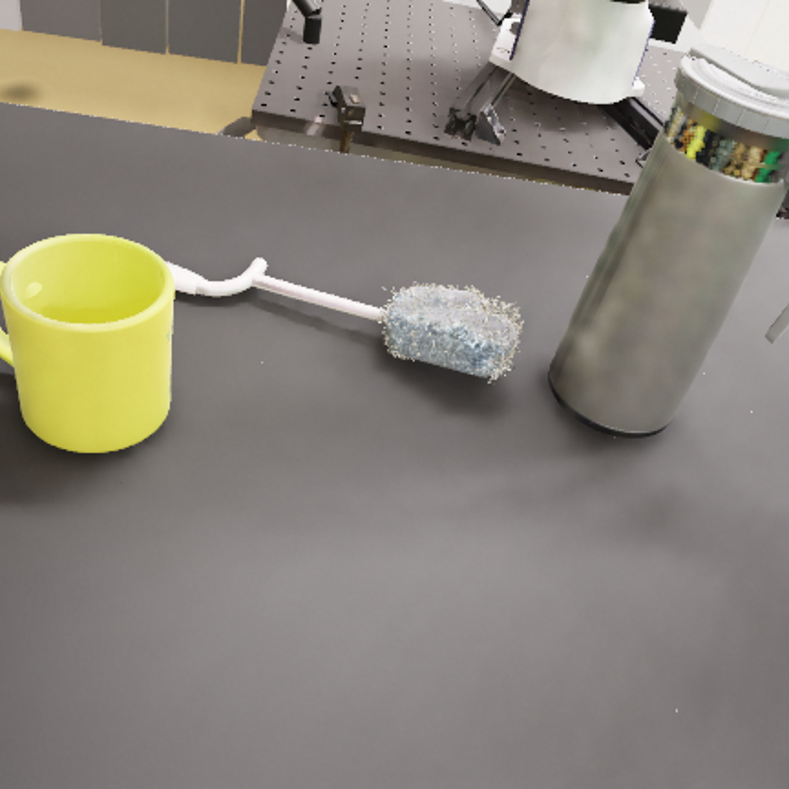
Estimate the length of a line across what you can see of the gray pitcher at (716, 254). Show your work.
True size ≈ 21.4 cm
Endpoints: (630, 438), (772, 137)
Size in pixels = sqrt((772 - 630)^2 + (438 - 137)^2) = 333 px
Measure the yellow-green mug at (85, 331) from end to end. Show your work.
True size ≈ 12.3 cm
Endpoints: (49, 239), (130, 445)
Size in pixels = sqrt((130 - 49)^2 + (445 - 239)^2) = 221 px
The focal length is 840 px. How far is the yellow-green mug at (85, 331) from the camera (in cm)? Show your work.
Distance = focal length * true size / size in pixels = 840 * 12.3 / 221 = 46.8 cm
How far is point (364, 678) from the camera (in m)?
0.41
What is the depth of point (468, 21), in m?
1.19
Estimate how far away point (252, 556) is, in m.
0.45
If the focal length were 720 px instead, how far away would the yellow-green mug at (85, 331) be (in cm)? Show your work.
Distance = focal length * true size / size in pixels = 720 * 12.3 / 221 = 40.1 cm
